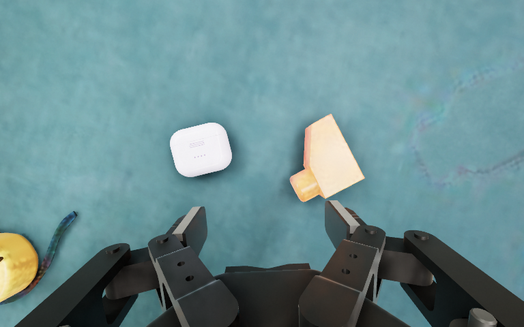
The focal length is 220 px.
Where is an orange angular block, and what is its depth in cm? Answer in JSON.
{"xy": [323, 154], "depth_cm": 19.1}
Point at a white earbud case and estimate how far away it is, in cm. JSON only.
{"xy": [200, 139], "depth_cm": 20.1}
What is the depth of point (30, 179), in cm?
22.8
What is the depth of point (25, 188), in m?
0.23
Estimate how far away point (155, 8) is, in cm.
22.1
